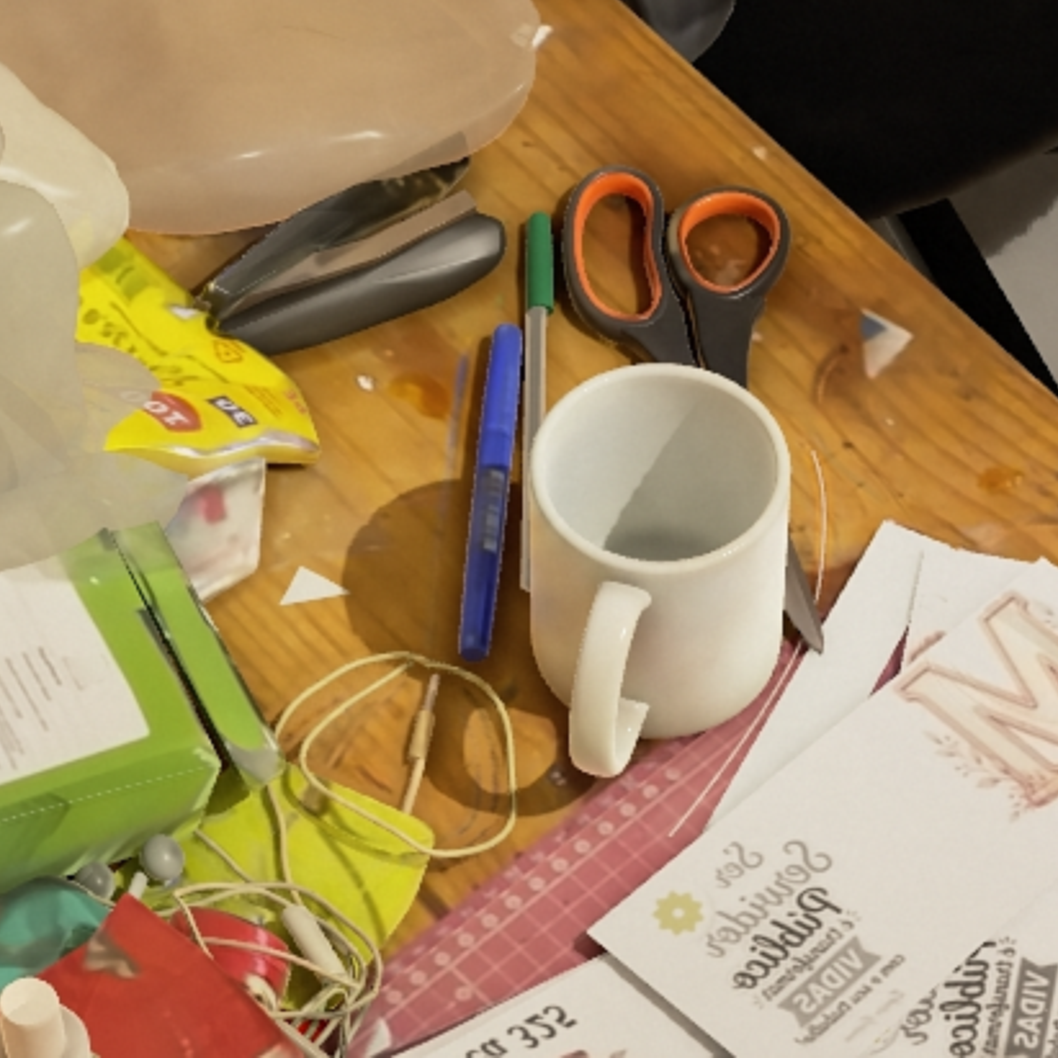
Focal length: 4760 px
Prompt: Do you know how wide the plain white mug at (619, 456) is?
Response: approximately 8 centimeters

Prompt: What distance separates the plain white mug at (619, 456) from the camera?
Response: approximately 156 centimeters

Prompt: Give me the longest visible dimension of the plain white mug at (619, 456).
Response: approximately 12 centimeters

